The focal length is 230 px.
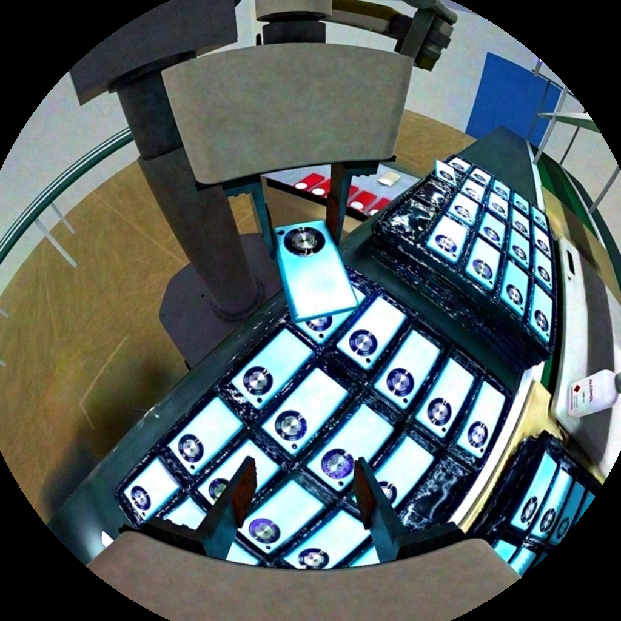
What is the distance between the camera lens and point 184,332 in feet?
2.466

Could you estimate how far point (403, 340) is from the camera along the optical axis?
0.315m

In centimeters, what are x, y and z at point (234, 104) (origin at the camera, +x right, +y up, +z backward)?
(-4.0, 10.8, -8.5)

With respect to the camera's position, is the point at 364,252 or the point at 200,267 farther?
the point at 200,267

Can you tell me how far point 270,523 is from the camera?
0.195 meters

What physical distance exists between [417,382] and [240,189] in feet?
0.968

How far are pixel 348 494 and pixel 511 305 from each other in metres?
0.343

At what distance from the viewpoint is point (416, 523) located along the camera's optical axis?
0.191m

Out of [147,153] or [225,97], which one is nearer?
[225,97]

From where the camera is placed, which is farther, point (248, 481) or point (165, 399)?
point (165, 399)

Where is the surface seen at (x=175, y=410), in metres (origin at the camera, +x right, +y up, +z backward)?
(-0.191, -0.141, -0.274)

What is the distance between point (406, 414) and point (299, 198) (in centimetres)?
80.5

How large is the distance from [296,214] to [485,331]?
2.374 ft

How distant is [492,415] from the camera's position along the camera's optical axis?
246 mm

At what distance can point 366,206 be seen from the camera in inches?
27.11

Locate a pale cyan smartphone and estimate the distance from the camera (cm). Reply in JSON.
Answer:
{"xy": [333, 469], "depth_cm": 23.1}

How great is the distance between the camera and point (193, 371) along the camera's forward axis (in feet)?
0.994

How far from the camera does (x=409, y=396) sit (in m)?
0.271
